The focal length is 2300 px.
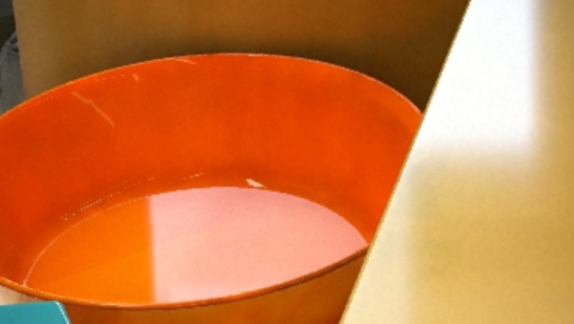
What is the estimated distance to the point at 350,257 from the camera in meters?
0.675

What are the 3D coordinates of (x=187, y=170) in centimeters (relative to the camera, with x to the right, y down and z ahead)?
(-3.5, 0.3, 80.3)

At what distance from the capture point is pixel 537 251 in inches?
12.78

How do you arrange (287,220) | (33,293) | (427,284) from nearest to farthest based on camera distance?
1. (427,284)
2. (33,293)
3. (287,220)

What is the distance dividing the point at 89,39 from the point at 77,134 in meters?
0.042

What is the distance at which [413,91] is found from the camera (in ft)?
2.603

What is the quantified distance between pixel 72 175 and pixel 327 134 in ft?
0.291

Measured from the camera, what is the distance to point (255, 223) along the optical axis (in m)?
0.777

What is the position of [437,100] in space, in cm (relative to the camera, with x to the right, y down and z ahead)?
(2.4, -1.0, 36.6)

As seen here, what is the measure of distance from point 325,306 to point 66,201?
0.442 feet

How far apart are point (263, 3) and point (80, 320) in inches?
6.36

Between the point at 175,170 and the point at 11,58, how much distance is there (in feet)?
0.363

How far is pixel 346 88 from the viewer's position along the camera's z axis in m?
0.779

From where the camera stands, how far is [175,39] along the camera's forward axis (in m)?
0.806

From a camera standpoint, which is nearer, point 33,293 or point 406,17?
point 33,293

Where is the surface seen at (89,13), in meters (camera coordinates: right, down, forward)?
(-0.070, -0.052, 0.809)

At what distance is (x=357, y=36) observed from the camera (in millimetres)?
788

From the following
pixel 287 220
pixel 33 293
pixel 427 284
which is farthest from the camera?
pixel 287 220

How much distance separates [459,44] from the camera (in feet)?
1.257

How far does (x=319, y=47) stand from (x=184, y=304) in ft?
0.528

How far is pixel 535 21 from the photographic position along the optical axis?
389 mm
